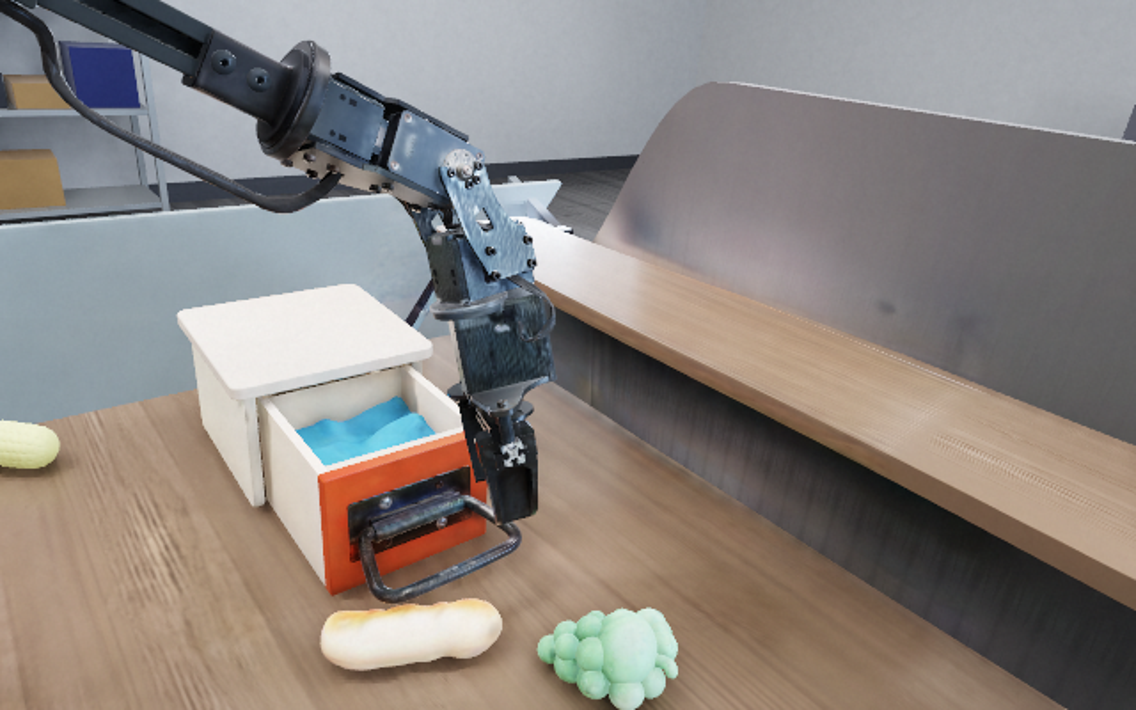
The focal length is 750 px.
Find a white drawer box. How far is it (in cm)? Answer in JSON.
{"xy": [261, 364], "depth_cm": 52.5}
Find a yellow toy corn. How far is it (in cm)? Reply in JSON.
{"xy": [23, 439], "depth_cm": 55.1}
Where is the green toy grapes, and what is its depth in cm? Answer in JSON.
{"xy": [599, 641], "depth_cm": 41.4}
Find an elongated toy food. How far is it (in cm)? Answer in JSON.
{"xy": [458, 625], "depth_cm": 42.6}
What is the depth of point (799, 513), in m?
0.722
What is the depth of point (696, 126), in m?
0.733
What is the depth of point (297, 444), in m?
0.470
